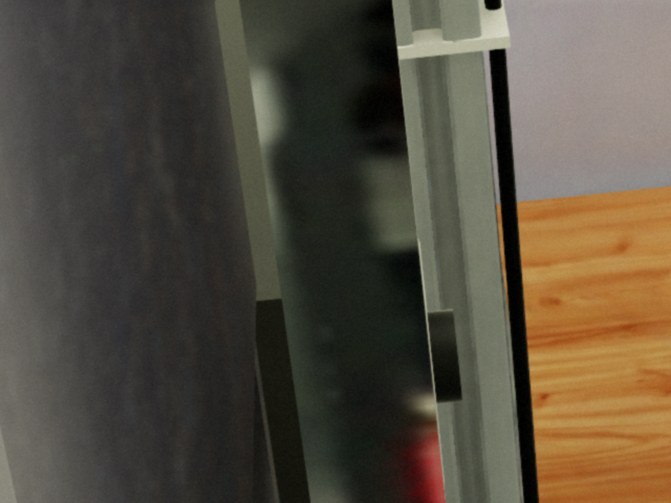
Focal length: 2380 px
Please tell me the depth of point (83, 46) as seen from the camera.
(1) 1.1 m (2) 0.7 m (3) 0.5 m (4) 1.6 m
(1) 1.1 m
Please report the distance between the lens and point (209, 364).
(1) 2.9 m (2) 5.6 m (3) 1.5 m (4) 10.9 m
(3) 1.5 m
How far away does point (173, 80) sit from the point where this was shot?
(1) 1.4 m (2) 2.8 m
(1) 1.4 m
How much further from the lens than point (174, 29) is point (589, 59)?
(1) 0.6 m (2) 0.4 m
(2) 0.4 m
Camera distance of point (147, 58)?
(1) 0.6 m (2) 5.4 m (3) 2.7 m (4) 1.3 m
(4) 1.3 m
